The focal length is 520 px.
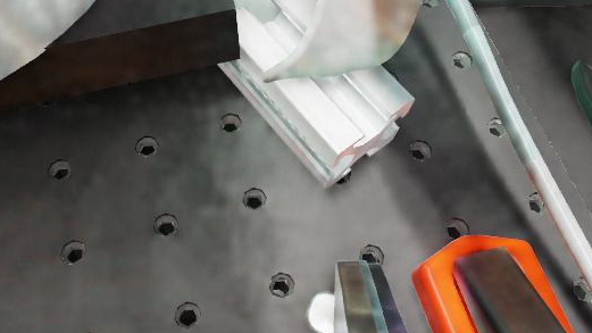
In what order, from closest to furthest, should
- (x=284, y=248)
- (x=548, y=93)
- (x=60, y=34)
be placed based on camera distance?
(x=60, y=34)
(x=284, y=248)
(x=548, y=93)

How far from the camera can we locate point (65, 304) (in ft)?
0.432

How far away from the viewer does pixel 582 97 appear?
0.173 metres

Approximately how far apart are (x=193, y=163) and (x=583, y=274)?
105 millimetres

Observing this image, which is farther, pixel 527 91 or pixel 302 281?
pixel 527 91

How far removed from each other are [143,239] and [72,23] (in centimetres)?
5.8

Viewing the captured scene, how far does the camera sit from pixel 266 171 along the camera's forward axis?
149mm

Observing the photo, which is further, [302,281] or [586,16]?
[586,16]

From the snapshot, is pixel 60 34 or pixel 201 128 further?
pixel 201 128

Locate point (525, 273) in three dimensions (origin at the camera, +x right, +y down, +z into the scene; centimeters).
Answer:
(5.7, 2.7, 13.0)

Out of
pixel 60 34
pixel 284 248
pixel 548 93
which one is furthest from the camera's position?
pixel 548 93

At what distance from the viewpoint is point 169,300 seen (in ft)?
0.437

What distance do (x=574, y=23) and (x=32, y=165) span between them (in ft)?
0.617

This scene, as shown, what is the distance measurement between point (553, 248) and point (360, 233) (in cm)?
5.3

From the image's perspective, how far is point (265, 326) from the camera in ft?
0.432

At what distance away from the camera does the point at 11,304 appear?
13.1cm

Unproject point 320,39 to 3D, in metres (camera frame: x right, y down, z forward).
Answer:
(0.006, -0.029, 0.120)

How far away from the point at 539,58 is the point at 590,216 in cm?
6.3

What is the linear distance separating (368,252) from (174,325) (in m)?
0.056

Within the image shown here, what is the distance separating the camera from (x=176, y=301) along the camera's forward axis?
13.3 centimetres

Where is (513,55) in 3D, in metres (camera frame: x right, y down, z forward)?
(0.075, -0.039, 0.184)

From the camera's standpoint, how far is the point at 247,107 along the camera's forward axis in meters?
0.158

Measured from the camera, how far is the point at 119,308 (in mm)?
132
